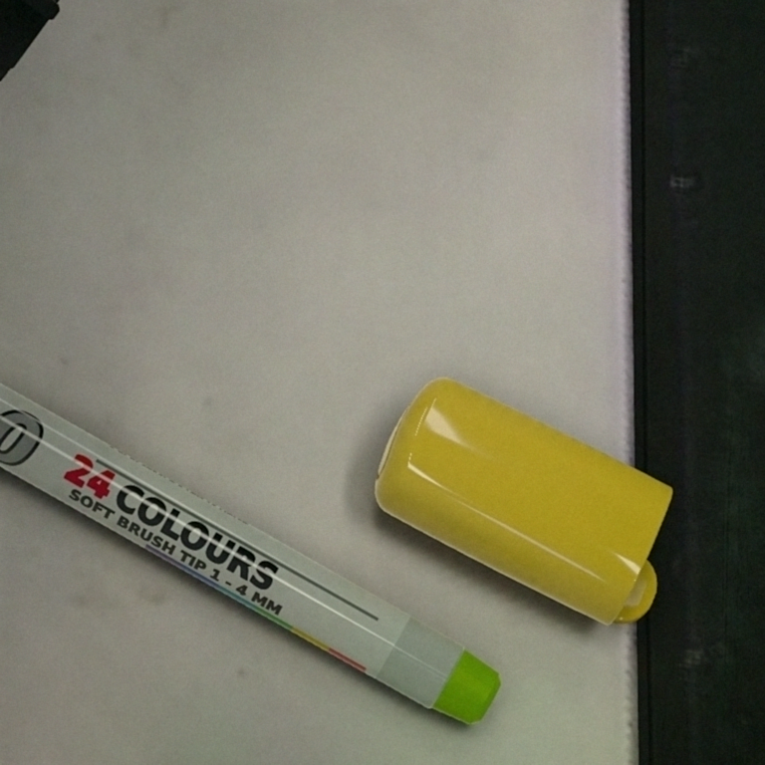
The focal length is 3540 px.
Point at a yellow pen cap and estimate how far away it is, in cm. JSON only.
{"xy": [585, 543], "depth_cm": 51.5}
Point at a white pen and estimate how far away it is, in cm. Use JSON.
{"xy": [74, 479], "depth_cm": 50.5}
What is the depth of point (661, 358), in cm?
56.2
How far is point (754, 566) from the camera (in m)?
0.545
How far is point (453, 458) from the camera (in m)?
0.516
